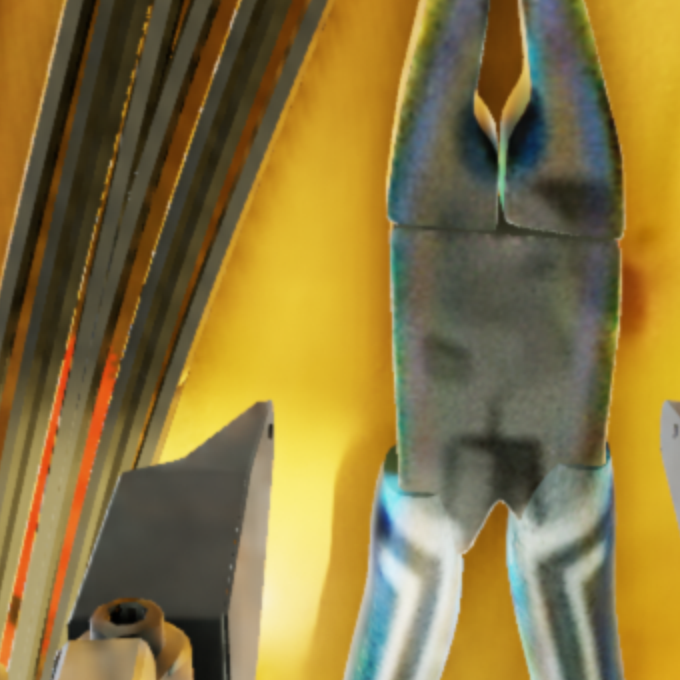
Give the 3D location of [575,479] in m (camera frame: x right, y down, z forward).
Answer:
(0.034, 0.020, 0.207)

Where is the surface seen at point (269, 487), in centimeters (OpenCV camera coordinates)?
(-0.8, 1.7, 16.3)

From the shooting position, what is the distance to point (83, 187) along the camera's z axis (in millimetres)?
189

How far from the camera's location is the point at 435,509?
0.213 metres

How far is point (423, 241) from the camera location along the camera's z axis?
0.185 meters

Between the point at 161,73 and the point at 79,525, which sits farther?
the point at 79,525

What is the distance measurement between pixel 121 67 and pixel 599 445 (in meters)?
0.086

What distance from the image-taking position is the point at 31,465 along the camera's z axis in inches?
8.66

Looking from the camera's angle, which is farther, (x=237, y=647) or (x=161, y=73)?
(x=161, y=73)

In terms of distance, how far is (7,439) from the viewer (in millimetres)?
218

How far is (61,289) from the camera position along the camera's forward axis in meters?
0.199

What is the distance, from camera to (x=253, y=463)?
141 millimetres

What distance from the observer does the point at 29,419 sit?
0.706ft

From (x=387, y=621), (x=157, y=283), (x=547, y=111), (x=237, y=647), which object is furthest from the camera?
(x=387, y=621)

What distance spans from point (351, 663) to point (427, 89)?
108mm

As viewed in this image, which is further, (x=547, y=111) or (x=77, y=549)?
(x=77, y=549)

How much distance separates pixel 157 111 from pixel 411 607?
0.288 feet

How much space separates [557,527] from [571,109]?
67 mm

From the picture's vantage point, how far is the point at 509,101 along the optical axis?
0.597 feet

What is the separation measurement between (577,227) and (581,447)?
3.7 cm

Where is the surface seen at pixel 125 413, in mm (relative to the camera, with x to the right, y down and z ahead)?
(-32, 11, 213)

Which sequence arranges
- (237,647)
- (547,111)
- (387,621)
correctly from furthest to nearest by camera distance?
(387,621)
(547,111)
(237,647)

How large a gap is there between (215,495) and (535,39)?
0.230 feet
